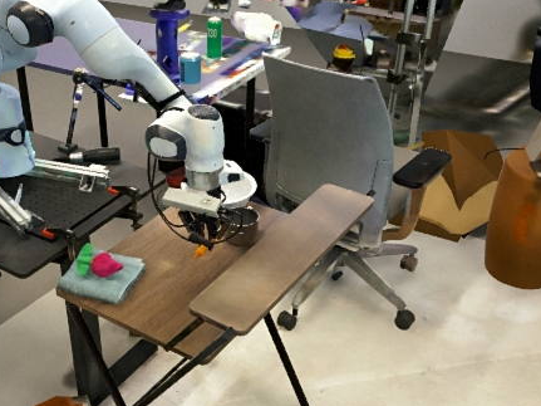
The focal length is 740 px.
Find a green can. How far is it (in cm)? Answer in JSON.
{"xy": [217, 45], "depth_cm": 290.1}
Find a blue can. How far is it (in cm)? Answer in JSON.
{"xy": [190, 58], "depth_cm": 256.3}
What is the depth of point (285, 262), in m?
1.64
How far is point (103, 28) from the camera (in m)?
1.58
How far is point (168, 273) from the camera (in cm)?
183.0
